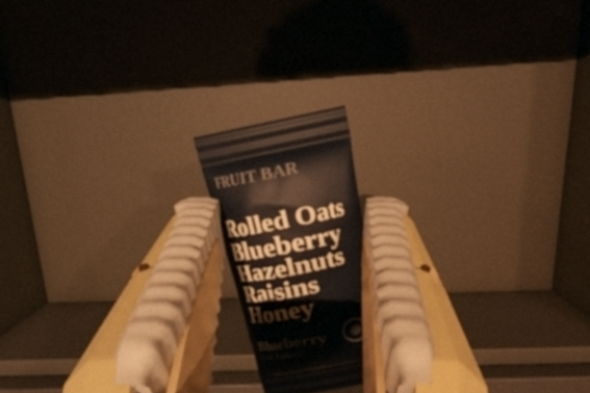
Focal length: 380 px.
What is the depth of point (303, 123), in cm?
14.8
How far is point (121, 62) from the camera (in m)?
0.32
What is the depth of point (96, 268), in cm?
36.1
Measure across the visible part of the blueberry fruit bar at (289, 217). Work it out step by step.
True size ~ 12.6 cm
Opposite edges: (269, 121), (326, 390)
Size in pixels = sqrt((326 - 269)**2 + (390 - 121)**2) = 275 px
